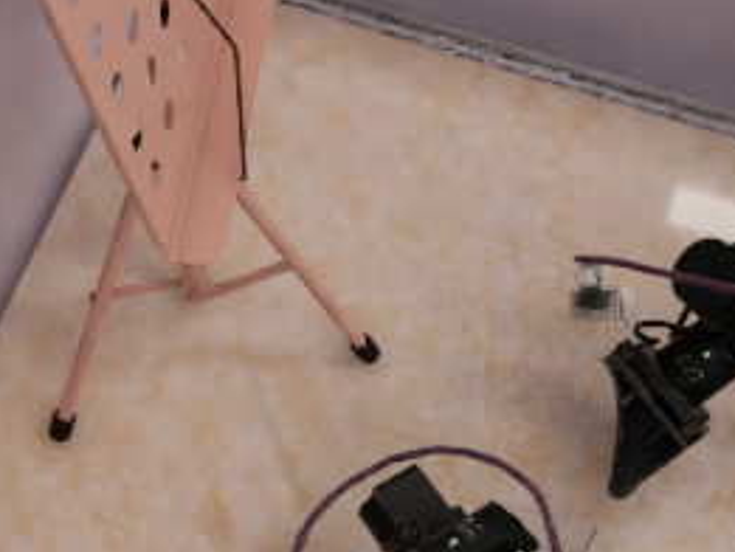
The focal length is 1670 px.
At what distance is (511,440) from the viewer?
4.834 feet

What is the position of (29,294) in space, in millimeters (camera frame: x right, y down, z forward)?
(-308, 17, 1526)

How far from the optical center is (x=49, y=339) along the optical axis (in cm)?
150.5

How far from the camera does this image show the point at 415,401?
1.489 meters

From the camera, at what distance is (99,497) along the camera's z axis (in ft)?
4.699

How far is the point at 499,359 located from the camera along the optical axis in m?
1.513

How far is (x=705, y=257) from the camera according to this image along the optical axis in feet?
4.209

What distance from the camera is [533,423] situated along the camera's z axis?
148.2 centimetres

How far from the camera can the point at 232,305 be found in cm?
152.9

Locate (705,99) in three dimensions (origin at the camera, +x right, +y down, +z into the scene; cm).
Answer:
(35.0, -18.2, 174.1)

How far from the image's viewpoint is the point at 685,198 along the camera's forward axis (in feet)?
5.267

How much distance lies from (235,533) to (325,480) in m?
0.092

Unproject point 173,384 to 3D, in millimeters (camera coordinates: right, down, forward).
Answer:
(-173, 97, 1488)
